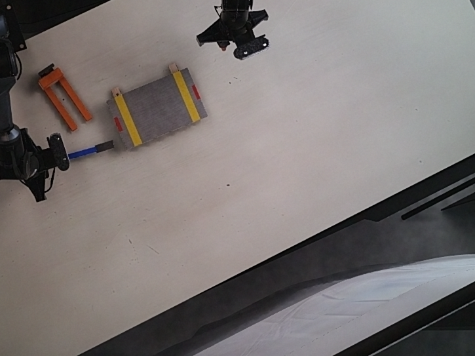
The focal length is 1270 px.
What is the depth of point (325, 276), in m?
3.614
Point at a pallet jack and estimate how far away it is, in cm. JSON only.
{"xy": [50, 77], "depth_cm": 287.0}
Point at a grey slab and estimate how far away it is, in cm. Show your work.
Location: (160, 101)
Edge pixels: (116, 125), (197, 91)
Span in the image = √((197 − 116)² + (125 − 91)²) = 88 px
Actual span ≈ 20.1 cm
Distance from the camera = focal length × actual span / span in the image = 1270 × 20.1 / 88 = 290.1 cm
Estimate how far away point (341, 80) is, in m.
2.977
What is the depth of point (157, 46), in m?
2.941
